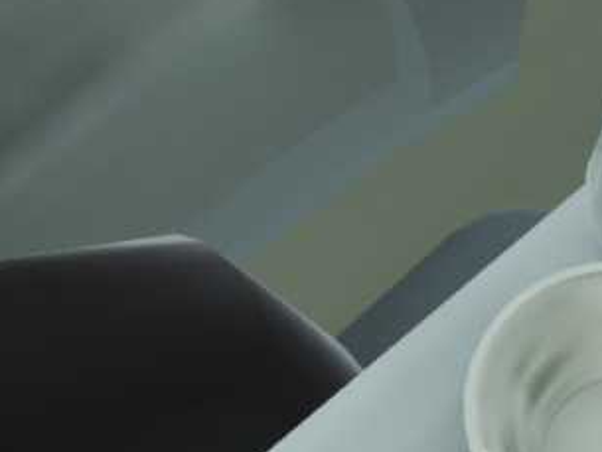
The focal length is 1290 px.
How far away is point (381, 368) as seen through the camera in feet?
1.277

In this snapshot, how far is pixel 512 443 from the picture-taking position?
1.078 feet

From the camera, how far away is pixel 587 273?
300 millimetres

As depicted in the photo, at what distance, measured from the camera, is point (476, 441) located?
294 millimetres

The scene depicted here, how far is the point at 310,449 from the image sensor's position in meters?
0.387

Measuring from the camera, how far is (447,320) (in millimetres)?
389

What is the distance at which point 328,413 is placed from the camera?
1.276ft

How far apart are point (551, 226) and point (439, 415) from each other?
67 millimetres

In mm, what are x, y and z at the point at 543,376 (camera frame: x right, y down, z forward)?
(64, 40, 340)

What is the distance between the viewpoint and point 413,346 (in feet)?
1.276

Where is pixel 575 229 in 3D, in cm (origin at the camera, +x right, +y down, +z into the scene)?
(8.3, 0.1, 38.7)

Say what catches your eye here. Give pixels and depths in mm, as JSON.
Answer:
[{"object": "white paper cup", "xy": [555, 419], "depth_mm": 365}]
